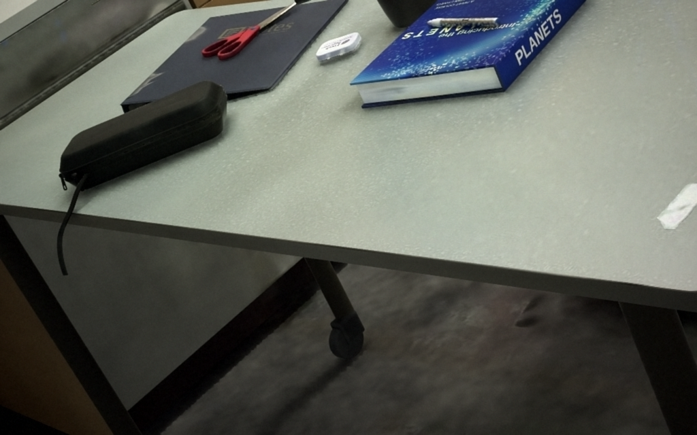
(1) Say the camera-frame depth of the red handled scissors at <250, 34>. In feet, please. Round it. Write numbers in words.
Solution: Six feet.
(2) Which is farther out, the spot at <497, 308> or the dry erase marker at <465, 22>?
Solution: The spot at <497, 308>.
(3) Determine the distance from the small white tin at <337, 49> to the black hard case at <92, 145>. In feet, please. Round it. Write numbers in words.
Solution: One foot.
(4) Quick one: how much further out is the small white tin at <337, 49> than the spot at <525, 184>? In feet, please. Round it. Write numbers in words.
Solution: Two feet.
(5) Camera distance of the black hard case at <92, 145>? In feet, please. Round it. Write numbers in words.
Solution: Five feet.
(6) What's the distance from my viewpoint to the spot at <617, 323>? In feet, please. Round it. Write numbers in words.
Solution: Seven feet.
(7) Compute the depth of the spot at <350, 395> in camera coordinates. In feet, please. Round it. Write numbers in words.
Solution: Eight feet.
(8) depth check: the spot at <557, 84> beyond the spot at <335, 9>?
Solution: No.
